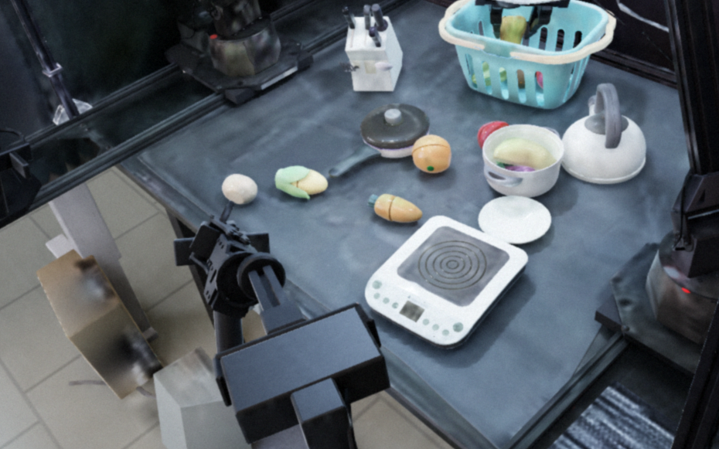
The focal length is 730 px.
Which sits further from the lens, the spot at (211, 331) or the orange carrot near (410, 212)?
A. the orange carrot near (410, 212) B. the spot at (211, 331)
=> B.
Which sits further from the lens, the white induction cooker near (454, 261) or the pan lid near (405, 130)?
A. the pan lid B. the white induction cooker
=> A.
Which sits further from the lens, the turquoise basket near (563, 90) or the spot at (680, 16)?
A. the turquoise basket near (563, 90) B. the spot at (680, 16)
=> A.
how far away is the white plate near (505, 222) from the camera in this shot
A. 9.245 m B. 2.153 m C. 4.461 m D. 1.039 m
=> D.
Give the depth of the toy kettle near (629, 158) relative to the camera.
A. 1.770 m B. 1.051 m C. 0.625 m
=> B.
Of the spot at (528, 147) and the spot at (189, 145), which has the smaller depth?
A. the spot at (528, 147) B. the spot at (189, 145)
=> A.
